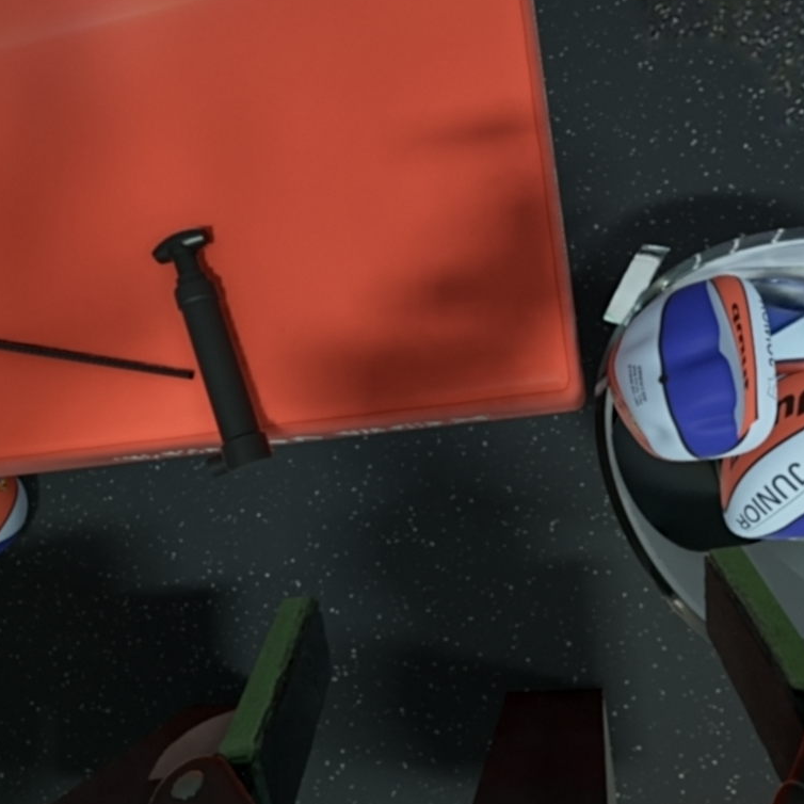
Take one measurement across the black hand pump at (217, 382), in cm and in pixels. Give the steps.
True span ≈ 21.4 cm
Opposite edges: (173, 233), (243, 470)
Apparent span = sqrt((243 - 173)^2 + (470 - 233)^2) = 247 px
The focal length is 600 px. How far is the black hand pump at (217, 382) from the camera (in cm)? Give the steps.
Depth = focal length * true span / apparent span = 600 * 21.4 / 247 = 52.0 cm
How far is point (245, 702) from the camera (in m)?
0.109
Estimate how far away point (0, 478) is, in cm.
95.5
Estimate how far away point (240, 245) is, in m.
0.541
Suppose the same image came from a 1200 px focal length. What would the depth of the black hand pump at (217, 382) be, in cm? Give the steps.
Depth = focal length * true span / apparent span = 1200 * 21.4 / 247 = 104.0 cm
